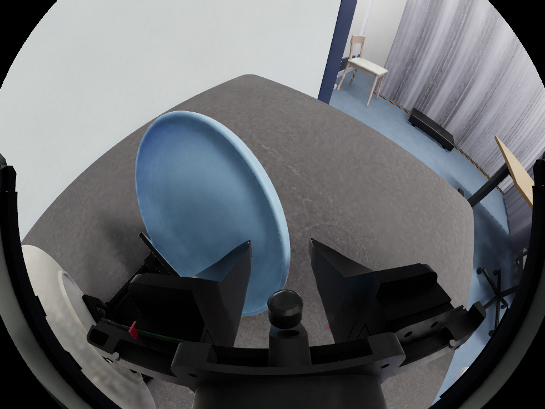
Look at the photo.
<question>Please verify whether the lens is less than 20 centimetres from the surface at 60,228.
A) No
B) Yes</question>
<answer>A) No</answer>
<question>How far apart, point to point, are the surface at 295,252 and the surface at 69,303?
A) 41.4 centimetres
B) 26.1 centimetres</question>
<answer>B) 26.1 centimetres</answer>
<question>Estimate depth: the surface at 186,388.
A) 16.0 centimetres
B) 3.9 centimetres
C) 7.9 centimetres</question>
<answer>A) 16.0 centimetres</answer>
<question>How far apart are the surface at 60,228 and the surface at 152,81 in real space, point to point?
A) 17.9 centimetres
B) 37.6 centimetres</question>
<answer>B) 37.6 centimetres</answer>
